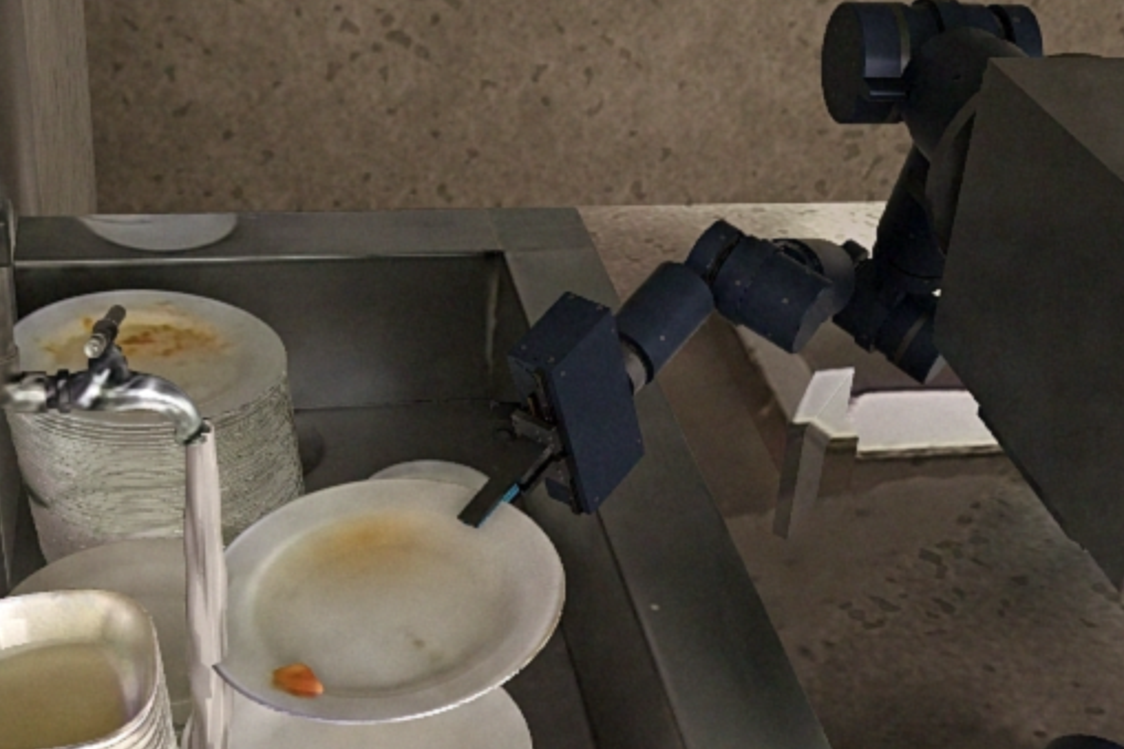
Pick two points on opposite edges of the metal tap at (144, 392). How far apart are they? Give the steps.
True span ≈ 8.3 cm
Endpoints: (58, 369), (196, 406)
Apparent span = √((196 - 58)² + (406 - 369)²) = 143 px
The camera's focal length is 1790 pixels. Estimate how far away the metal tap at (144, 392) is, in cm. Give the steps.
Depth = focal length × true span / apparent span = 1790 × 8.3 / 143 = 103.9 cm
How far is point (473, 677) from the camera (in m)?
1.16
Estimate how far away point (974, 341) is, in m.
1.16
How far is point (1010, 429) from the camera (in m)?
1.11
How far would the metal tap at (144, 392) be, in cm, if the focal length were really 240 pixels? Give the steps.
Depth = focal length × true span / apparent span = 240 × 8.3 / 143 = 13.9 cm
